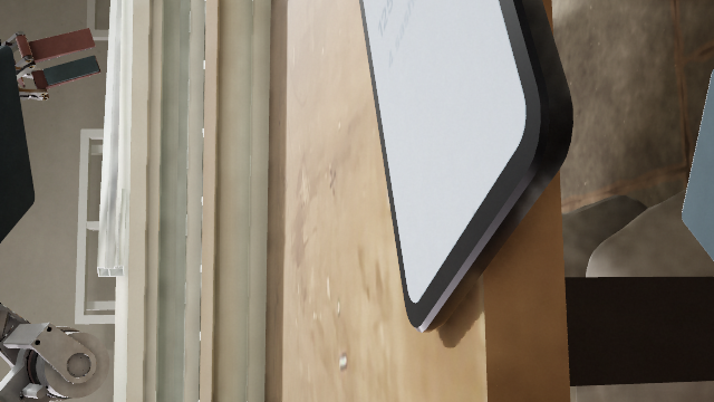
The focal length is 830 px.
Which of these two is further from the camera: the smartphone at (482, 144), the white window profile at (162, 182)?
white window profile
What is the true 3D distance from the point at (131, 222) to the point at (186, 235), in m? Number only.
0.034
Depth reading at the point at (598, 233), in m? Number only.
1.584
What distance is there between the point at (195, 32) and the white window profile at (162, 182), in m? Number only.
0.091
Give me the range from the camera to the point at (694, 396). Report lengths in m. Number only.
1.141
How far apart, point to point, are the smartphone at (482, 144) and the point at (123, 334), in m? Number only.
1.540
